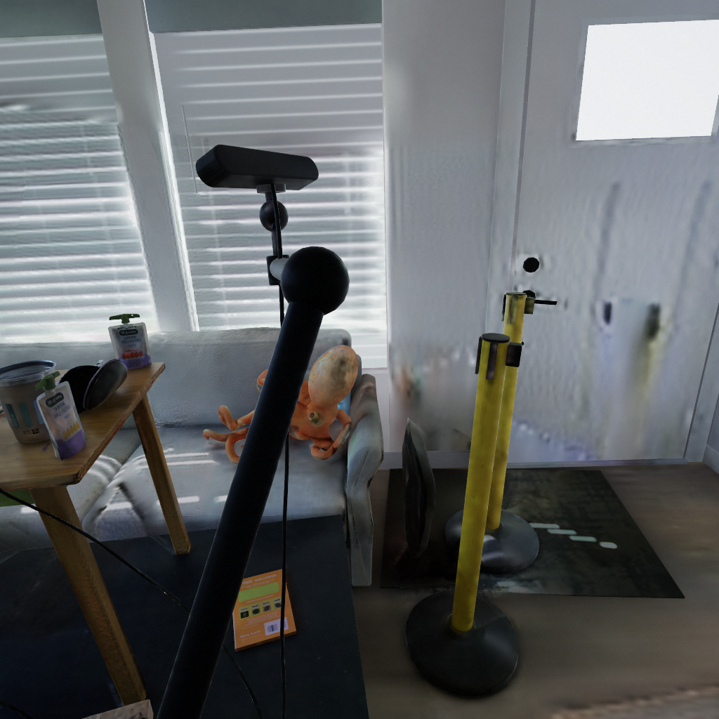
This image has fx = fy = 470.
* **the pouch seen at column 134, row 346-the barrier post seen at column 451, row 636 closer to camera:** The pouch
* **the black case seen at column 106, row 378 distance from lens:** 0.892 metres
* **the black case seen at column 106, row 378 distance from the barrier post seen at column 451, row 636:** 1.200 metres
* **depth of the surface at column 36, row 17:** 1.746 metres
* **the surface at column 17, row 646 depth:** 1.035 metres
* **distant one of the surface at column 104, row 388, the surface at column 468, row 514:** The surface at column 468, row 514
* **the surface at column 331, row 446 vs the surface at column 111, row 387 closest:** The surface at column 111, row 387
